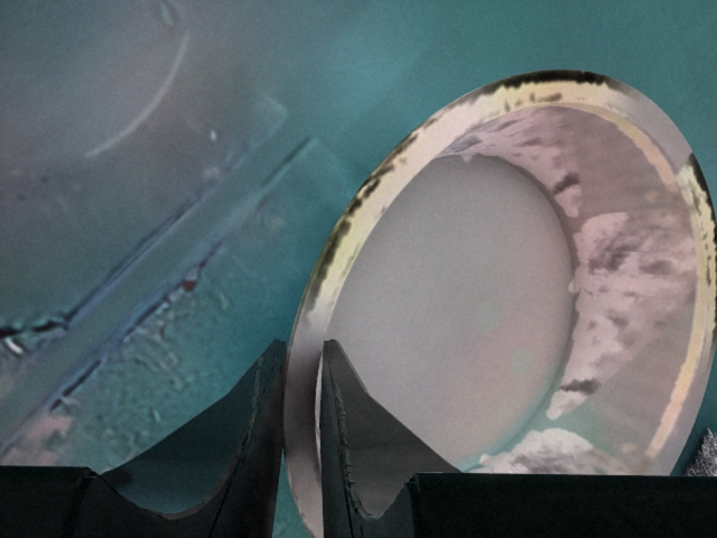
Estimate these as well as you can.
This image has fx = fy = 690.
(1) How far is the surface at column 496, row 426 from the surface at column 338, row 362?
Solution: 10.6 centimeters
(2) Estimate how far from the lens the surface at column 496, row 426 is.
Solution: 21.6 centimeters
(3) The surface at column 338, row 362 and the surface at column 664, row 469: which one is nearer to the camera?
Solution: the surface at column 338, row 362
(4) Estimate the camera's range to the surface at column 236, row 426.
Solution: 9.4 centimeters
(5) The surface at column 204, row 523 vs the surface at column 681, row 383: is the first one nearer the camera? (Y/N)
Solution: Y
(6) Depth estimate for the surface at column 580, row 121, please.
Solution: 16.7 centimeters
